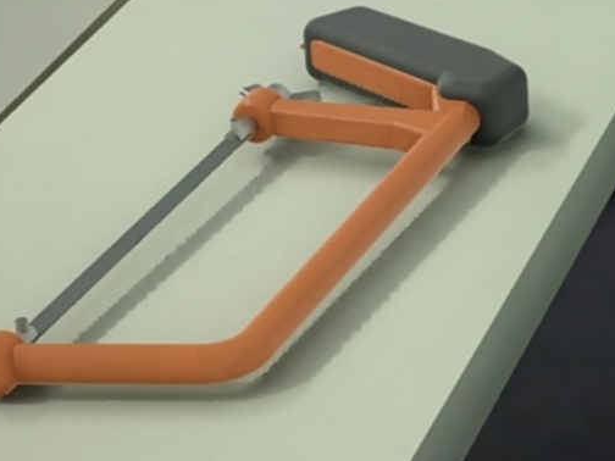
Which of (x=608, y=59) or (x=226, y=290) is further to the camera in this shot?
(x=608, y=59)

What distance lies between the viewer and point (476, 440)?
224.7cm

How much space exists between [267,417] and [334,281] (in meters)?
0.062

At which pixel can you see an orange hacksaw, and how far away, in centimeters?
(463, 106), 88.7 centimeters

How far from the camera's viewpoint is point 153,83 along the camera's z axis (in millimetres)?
972

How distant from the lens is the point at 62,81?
98.0cm

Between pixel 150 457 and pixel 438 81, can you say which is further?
pixel 438 81

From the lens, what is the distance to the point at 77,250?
85.5 cm

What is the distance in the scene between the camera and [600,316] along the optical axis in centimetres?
242.3

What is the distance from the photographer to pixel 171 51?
39.26 inches

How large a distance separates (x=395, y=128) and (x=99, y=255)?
102 millimetres

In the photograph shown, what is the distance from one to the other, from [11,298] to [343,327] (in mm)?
101

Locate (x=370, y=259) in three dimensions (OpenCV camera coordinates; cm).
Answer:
(1.8, 0.8, 83.5)

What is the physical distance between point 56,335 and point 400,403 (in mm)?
109

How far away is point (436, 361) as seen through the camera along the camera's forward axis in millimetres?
775

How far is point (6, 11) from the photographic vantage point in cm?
104.5

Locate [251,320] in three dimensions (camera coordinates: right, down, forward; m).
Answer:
(-0.016, 0.025, 0.805)

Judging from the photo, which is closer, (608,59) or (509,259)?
(509,259)
